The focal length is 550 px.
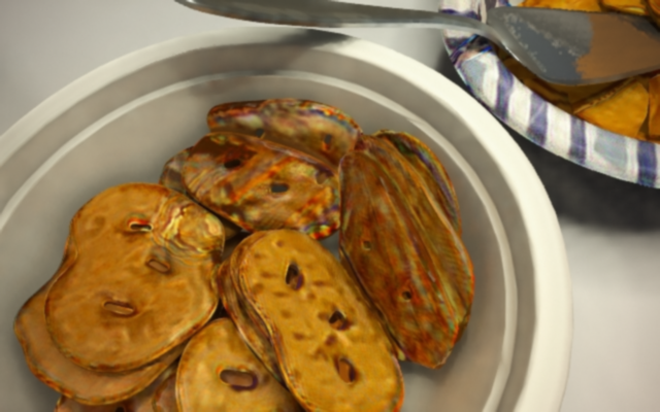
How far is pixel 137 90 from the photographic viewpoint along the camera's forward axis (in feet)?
0.543

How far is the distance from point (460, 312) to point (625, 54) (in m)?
0.132

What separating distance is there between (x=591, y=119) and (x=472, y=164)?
0.255 ft

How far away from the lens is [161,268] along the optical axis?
0.518ft

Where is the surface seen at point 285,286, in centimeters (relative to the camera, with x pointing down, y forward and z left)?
(2.2, 14.7, 1.2)

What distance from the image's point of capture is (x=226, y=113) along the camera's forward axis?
0.173 m

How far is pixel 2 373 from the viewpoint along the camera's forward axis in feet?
0.450

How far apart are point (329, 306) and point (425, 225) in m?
0.035

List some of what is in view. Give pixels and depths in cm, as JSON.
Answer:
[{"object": "flat brown snack", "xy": [72, 384], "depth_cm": 13.3}, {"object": "metal serving utensil", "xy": [622, 39], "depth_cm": 21.4}, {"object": "patterned bowl", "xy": [527, 121], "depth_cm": 17.1}]

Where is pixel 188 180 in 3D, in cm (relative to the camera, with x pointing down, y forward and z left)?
(-0.8, 17.4, 4.5)

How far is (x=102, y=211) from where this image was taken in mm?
161

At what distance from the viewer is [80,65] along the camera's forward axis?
248 mm

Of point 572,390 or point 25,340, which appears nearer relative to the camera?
point 25,340

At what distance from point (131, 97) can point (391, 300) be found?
0.098 meters

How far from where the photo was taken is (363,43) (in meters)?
0.161

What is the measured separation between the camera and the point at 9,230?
14.8 cm

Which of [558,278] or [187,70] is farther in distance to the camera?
[187,70]
